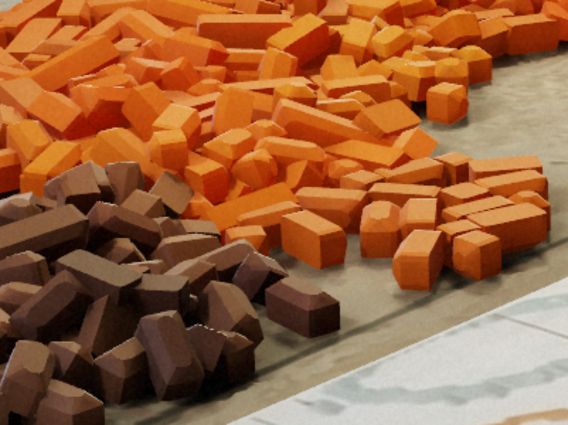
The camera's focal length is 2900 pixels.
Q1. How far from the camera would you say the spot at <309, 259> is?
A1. Approx. 0.563 m

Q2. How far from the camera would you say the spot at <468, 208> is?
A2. Approx. 0.568 m

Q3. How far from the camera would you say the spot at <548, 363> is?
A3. Approx. 0.509 m

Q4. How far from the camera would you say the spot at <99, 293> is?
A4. Approx. 0.514 m

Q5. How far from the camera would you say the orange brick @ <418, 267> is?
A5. Approx. 0.546 m

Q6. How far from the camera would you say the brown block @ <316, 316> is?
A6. Approx. 0.527 m

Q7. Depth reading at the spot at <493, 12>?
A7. Approx. 0.693 m

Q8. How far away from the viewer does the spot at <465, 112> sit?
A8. Approx. 0.643 m

